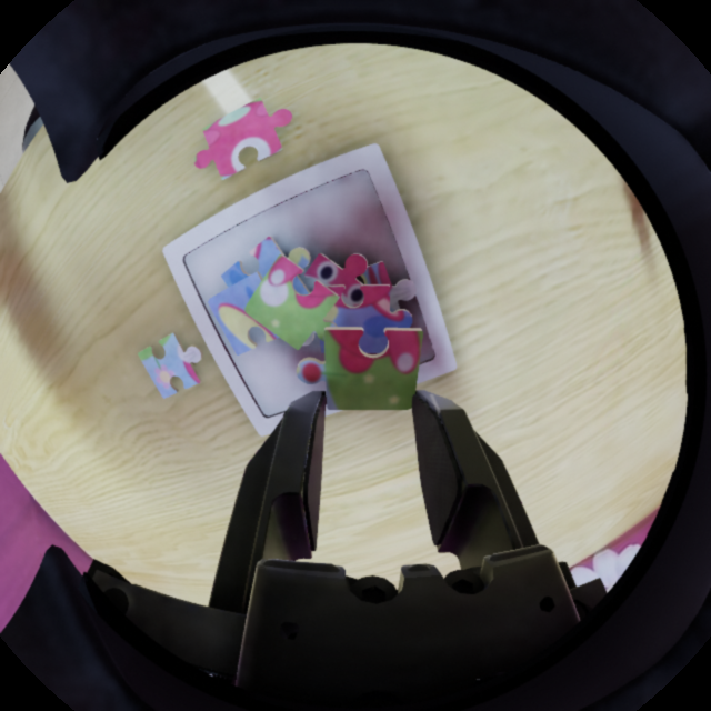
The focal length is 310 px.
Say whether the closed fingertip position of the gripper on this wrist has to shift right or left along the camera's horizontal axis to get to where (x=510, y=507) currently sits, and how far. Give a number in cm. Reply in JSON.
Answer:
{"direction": "right", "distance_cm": 2.8}

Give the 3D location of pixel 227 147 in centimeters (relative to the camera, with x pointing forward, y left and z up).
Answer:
(10.9, 5.7, 9.2)

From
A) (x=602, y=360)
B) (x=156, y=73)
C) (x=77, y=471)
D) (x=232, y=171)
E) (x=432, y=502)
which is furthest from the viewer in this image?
(x=77, y=471)

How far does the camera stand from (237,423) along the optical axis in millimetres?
163

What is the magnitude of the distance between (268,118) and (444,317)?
0.12m

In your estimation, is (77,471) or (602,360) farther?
(77,471)

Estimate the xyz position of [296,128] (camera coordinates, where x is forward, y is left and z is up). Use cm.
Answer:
(10.9, 2.6, 9.9)

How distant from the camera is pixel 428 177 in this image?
118 millimetres

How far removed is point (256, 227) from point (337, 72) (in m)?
0.08

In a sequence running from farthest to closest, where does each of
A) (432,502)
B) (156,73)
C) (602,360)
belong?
1. (602,360)
2. (432,502)
3. (156,73)

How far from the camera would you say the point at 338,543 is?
20.4 centimetres

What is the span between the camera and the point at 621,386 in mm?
158

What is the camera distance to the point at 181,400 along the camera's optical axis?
15.8 centimetres

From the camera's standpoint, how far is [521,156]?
11.2cm

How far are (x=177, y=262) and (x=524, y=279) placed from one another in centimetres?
16.7

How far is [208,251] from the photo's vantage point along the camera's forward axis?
126 mm

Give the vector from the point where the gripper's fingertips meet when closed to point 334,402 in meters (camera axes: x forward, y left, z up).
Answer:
(-0.003, 0.012, -0.001)

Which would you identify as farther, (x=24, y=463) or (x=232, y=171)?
(x=24, y=463)

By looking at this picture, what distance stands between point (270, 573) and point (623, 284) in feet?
0.69

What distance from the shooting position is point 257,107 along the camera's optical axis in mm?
102

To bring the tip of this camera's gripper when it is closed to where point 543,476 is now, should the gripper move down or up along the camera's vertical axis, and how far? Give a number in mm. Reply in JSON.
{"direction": "down", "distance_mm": 71}

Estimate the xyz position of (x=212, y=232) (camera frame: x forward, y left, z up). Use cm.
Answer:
(12.1, 6.3, 5.4)

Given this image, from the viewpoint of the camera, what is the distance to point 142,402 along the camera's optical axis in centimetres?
15.9

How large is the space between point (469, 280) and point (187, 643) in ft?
0.50

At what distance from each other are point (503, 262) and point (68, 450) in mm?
344

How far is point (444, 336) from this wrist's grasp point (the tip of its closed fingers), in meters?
0.05

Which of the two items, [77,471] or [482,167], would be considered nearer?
[482,167]
